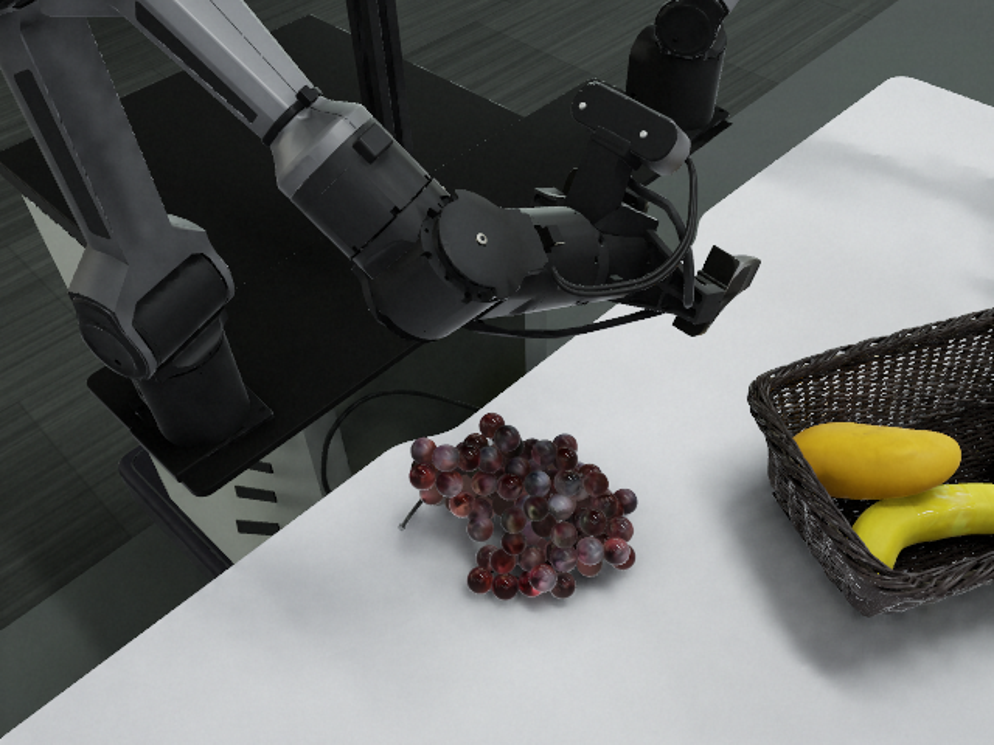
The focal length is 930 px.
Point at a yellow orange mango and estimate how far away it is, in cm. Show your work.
Location: (862, 450)
Edges: (877, 425), (877, 499)
Size in the image = 499 - 425 = 74 px
Physical size ≈ 5.2 cm
Distance = focal length * physical size / size in the image = 930 * 5.2 / 74 = 65.4 cm
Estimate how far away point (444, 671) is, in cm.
61.4
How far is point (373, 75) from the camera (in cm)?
79.4
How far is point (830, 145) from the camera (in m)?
1.018
